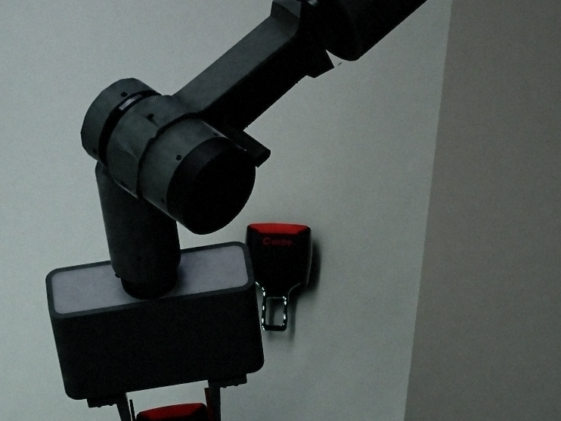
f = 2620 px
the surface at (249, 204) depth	2.06 m
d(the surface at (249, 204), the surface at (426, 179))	0.14 m
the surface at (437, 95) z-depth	2.10 m
